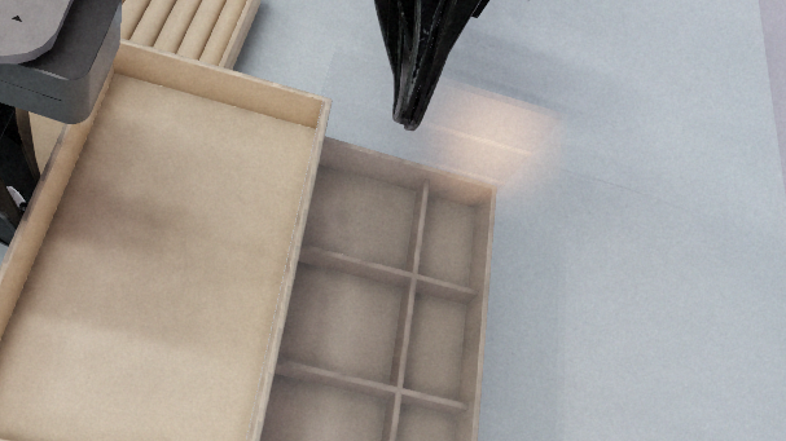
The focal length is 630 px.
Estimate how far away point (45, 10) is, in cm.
17.7
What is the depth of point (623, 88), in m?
0.530
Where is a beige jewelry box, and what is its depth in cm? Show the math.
Pixel: (469, 211)
Opposite edges: (282, 280), (564, 351)
Size in pixels = sqrt((564 - 282)^2 + (351 - 280)^2) = 291 px
Real size: about 13.5 cm
Distance = focal length * real size / size in pixels = 630 * 13.5 / 291 = 29.2 cm
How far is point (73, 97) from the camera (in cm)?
18.4
